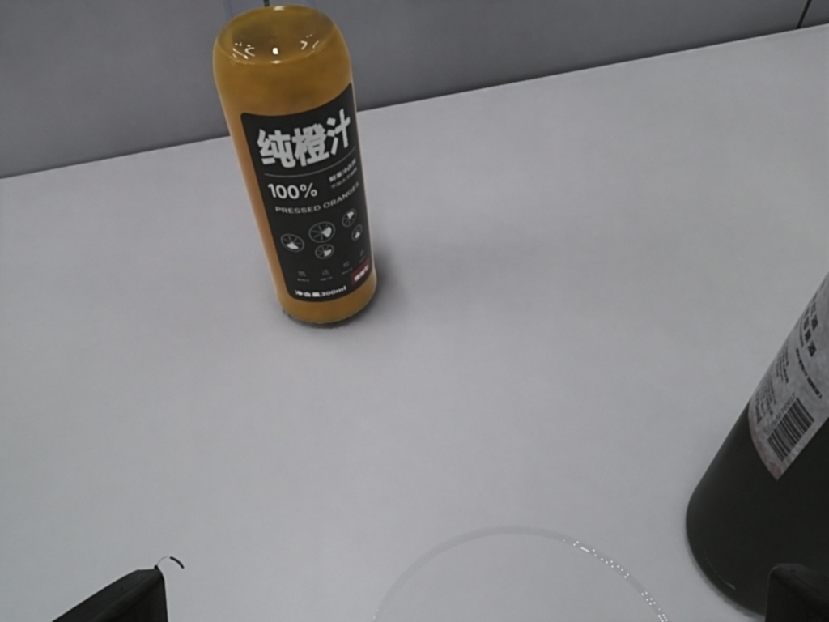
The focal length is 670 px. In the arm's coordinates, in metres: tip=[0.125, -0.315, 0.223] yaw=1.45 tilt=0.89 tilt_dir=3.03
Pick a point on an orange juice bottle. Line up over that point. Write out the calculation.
Orange juice bottle: at (288, 156)
Where the gripper would land: below the image
Error right in the image ≈ -0.060 m
Error up in the image ≈ 0.181 m
Image right, in the arm's axes = (cos(yaw), sin(yaw)) = (cos(1.45), sin(1.45)) = (0.121, 0.993)
Image up, in the arm's axes = (-sin(yaw), cos(yaw)) = (-0.993, 0.121)
Move = error right · image right + error up · image up = -0.060 · (0.121, 0.993) + 0.181 · (-0.993, 0.121) = (-0.187, -0.038) m
New position = tip + move = (0.125, -0.315) + (-0.187, -0.038) = (-0.062, -0.353) m
Distance to move = √((-0.187)² + (-0.038)²) = 0.191 m
Already lined up (within 0.02 m)? 0.191 ≥ 0.02, so no
